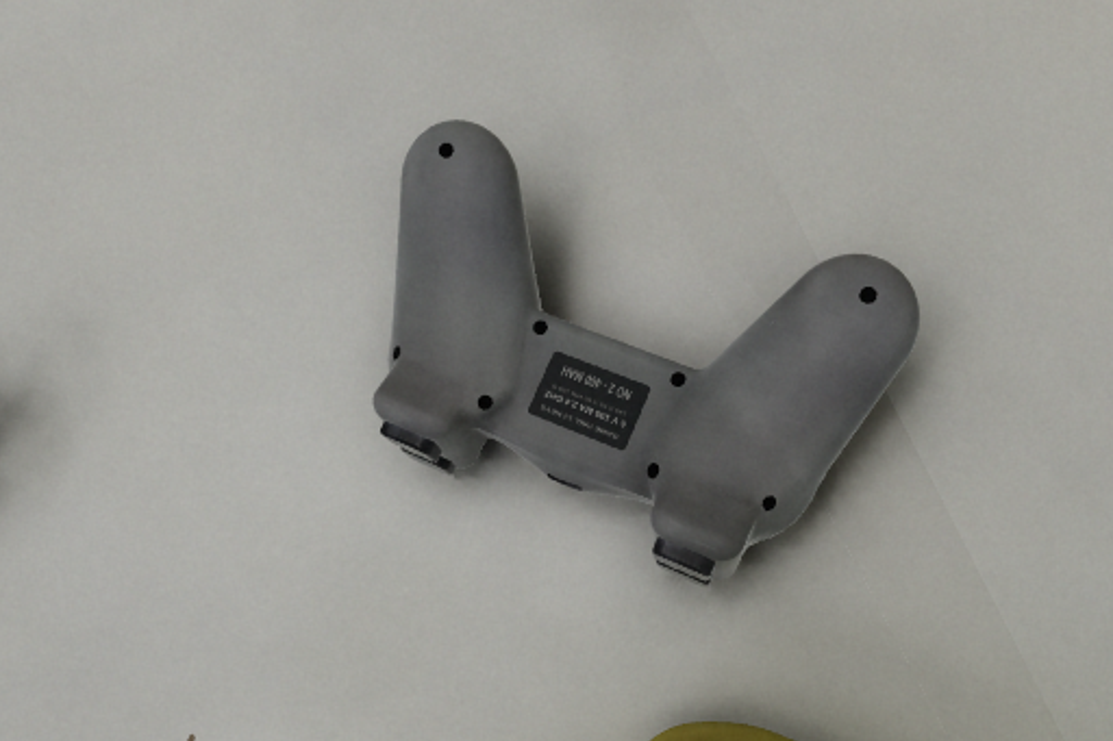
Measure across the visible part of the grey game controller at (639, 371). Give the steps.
Physical size ≈ 13.0 cm
Endpoints: (393, 289), (847, 441)
Size in pixels = sqrt((847 - 393)^2 + (441 - 289)^2) = 479 px
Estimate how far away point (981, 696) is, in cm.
24.2
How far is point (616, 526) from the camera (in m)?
0.266
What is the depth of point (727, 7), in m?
0.306
